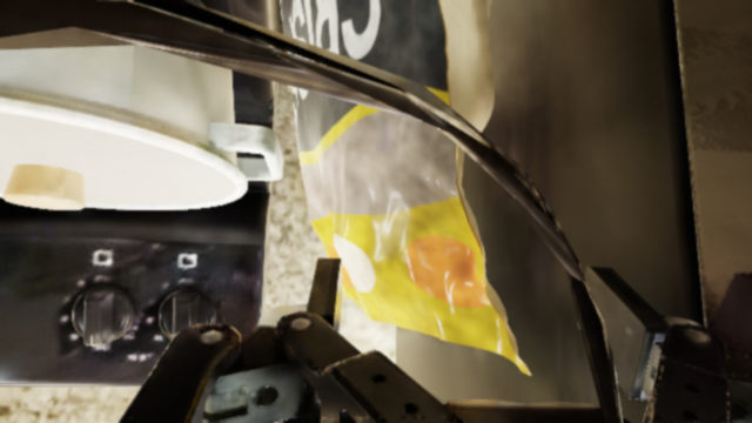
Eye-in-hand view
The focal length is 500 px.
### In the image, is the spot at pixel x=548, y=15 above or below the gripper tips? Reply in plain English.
The spot at pixel x=548, y=15 appears above the gripper tips in the image.

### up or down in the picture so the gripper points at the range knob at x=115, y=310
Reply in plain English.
Down.

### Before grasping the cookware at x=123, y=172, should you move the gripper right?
No.

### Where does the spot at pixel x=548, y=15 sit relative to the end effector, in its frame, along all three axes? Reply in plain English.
Go 6.1 centimetres right, 8.8 centimetres up and 11.8 centimetres forward.

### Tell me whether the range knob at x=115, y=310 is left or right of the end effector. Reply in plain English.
My answer: left.

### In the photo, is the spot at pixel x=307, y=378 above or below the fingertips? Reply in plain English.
In the photo, the spot at pixel x=307, y=378 is below the fingertips.

